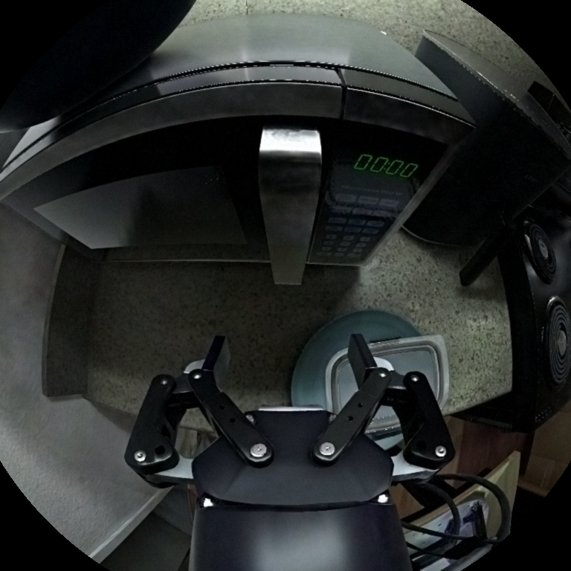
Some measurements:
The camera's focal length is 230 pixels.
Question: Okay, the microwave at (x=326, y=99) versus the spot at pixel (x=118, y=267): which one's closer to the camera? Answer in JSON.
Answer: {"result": "microwave at (x=326, y=99)"}

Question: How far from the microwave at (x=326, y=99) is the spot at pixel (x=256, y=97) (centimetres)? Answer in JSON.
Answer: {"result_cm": 3.6}

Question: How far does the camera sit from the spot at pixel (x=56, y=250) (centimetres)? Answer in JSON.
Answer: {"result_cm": 25.1}

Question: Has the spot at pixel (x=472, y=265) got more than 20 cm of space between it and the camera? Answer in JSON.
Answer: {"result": true}

